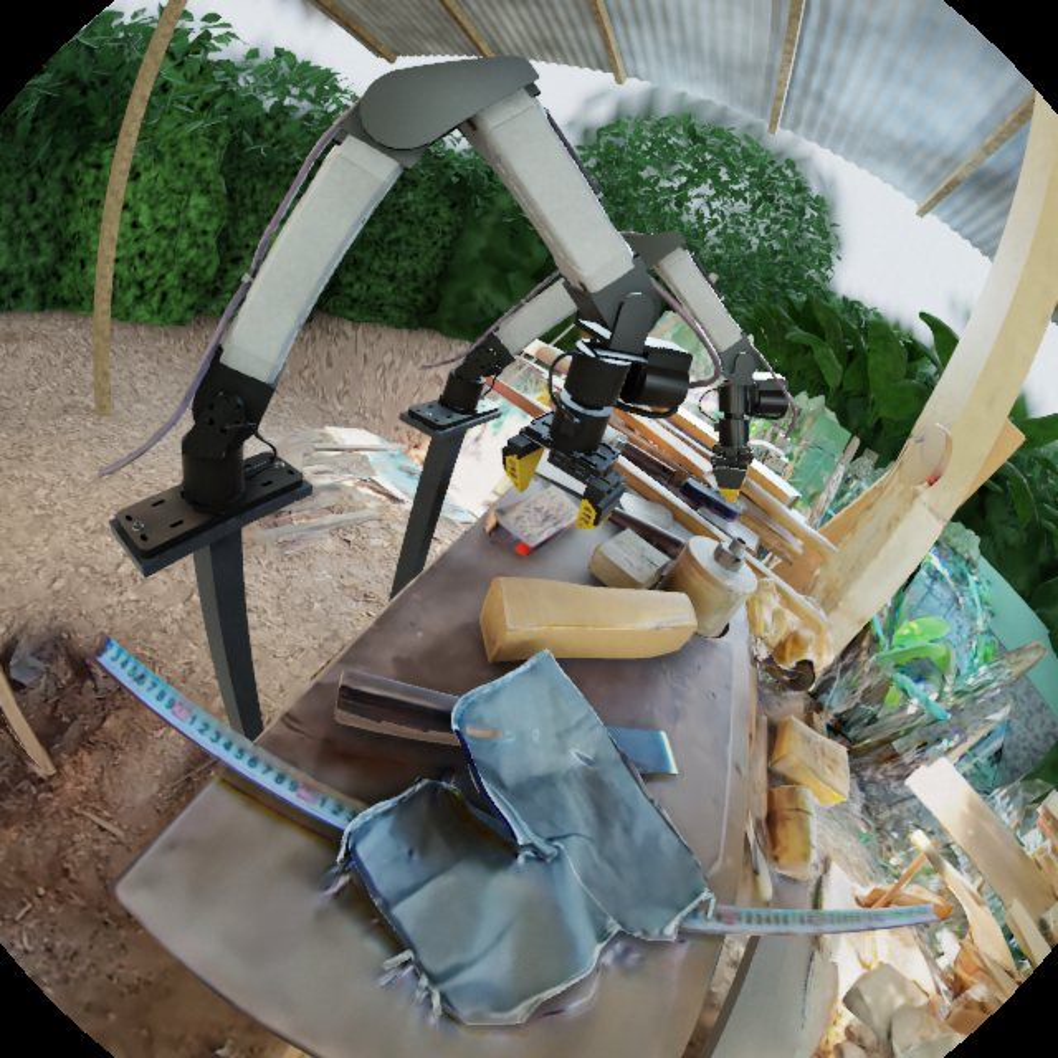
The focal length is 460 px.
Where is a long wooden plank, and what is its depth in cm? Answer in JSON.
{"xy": [762, 501], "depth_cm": 79.9}
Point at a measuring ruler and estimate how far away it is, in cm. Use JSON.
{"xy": [271, 777], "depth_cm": 22.1}
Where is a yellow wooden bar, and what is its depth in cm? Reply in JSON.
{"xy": [571, 622], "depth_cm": 37.0}
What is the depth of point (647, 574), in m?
0.499
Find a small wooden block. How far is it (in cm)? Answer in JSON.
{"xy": [640, 561], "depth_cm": 51.7}
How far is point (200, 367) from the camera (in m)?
0.264
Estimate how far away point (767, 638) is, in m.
0.624
